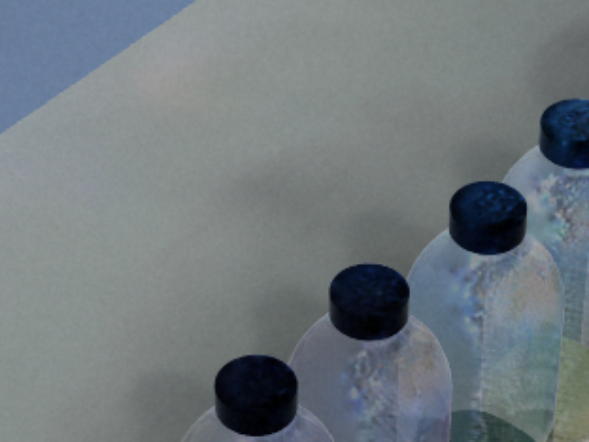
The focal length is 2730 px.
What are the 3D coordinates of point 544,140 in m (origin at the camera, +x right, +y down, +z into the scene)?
(0.128, -0.041, 1.407)

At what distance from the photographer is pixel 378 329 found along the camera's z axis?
4.287 feet

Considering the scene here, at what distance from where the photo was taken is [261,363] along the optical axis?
127.7cm

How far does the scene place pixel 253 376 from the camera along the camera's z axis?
1.271 m

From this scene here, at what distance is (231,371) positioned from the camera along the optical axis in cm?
127.4

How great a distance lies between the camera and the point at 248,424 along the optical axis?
125.9 cm

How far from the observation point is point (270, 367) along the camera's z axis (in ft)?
4.184

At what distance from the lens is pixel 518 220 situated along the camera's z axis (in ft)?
4.438

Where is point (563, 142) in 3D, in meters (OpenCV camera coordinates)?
(0.137, -0.040, 1.398)

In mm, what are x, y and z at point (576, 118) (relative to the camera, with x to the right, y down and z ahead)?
(145, -53, 1412)

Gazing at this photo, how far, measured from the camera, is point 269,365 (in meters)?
1.276

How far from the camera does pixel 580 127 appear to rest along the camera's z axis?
1.406 meters
